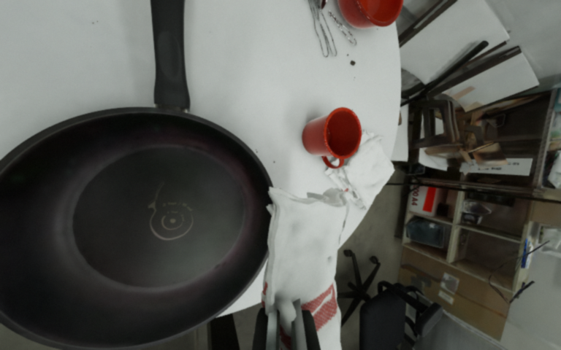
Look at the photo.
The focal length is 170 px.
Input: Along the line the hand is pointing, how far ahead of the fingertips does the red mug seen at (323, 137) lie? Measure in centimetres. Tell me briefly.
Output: I'd say 19.3 centimetres.
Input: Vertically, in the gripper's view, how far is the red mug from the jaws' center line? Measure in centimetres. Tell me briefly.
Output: Around 13.6 centimetres up, I think.
